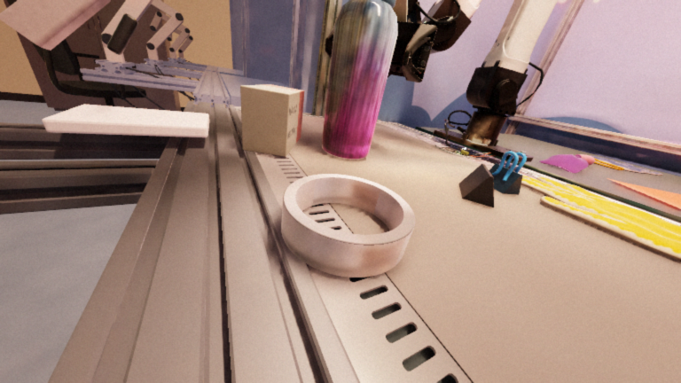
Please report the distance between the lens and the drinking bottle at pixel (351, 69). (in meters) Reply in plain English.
0.247 m.
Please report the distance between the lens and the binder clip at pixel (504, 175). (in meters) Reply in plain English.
0.285 m.
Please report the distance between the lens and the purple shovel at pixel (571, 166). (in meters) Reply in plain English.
0.483 m.
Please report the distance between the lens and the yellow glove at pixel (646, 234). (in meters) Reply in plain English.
0.214 m.
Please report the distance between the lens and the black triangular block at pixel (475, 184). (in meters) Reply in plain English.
0.238 m.
